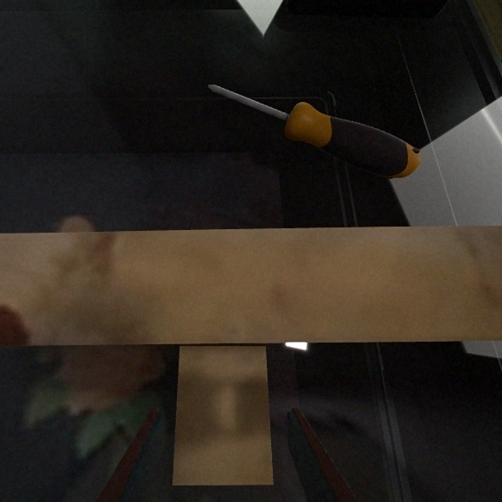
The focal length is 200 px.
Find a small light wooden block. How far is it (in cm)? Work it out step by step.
Position in the image: (227, 405)
Endpoints: (176, 414), (269, 414)
Apparent span = 269 - 176 = 93 px
Actual span: about 6.1 cm
Distance from the camera = focal length * actual span / apparent span = 200 * 6.1 / 93 = 13.1 cm
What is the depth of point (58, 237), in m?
0.15
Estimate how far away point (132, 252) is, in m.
0.14
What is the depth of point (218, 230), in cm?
14.7
